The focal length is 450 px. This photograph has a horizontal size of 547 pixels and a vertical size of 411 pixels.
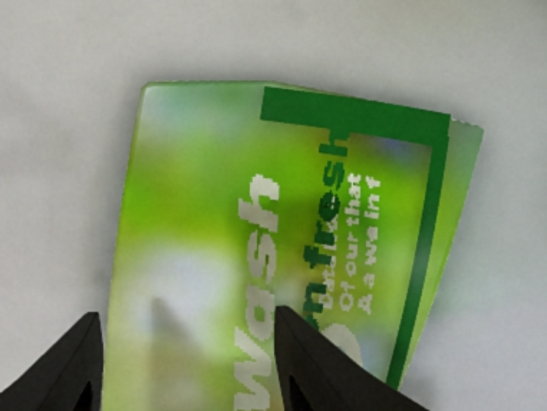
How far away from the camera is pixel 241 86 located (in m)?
0.149

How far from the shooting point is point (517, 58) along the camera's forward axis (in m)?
0.174

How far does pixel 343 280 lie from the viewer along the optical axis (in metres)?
0.165

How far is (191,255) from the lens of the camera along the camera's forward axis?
152mm

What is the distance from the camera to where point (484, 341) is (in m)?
0.208

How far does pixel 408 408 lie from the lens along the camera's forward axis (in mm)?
72

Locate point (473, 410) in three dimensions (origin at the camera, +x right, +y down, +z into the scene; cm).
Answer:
(7.4, 7.8, 21.7)

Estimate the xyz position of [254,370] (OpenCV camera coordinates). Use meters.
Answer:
(-0.009, 0.056, 0.171)

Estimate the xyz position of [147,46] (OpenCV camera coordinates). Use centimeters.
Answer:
(-4.4, -5.5, 14.5)

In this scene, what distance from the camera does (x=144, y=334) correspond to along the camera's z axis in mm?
162

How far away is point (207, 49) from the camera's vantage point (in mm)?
150

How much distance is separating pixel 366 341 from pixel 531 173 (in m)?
0.085

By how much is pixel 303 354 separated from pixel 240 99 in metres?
0.087

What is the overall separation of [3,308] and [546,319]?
20.8 centimetres

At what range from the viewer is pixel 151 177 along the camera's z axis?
0.482 feet

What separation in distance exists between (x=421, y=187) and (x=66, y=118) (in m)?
0.124

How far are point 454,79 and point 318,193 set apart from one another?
0.210 ft
